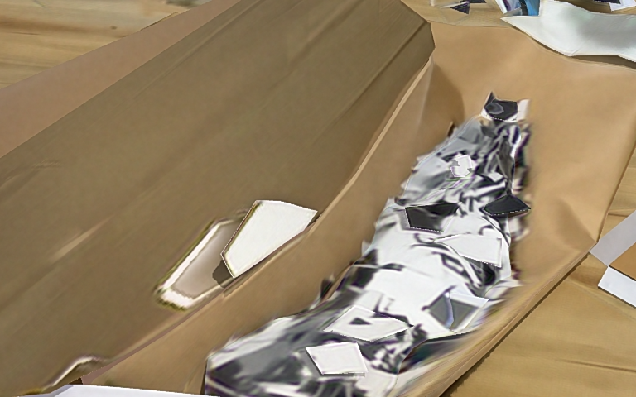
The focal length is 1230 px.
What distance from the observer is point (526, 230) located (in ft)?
2.959

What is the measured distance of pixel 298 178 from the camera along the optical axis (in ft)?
2.677

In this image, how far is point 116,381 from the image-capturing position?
0.752 m

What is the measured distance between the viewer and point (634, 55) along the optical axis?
3.292ft

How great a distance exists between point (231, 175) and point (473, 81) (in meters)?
0.278

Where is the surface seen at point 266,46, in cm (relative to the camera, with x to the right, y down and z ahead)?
(-3.5, -10.4, 84.0)

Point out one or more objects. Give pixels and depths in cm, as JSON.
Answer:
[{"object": "white paper scrap", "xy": [260, 222], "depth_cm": 77.9}, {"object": "loose scrap", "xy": [514, 203], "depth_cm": 91.3}]

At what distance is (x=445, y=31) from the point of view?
1064 mm

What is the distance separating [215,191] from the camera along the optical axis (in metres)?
0.803

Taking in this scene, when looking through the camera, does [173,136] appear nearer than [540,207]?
Yes

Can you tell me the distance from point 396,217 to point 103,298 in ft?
0.776

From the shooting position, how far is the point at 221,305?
780mm

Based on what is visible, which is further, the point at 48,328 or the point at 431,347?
the point at 431,347

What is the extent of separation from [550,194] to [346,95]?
0.592 ft

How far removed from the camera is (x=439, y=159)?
0.948 meters

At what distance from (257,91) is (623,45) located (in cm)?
34.8

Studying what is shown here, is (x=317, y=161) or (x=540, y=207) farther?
(x=540, y=207)

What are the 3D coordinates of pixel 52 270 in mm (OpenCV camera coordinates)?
(-164, 44, 763)
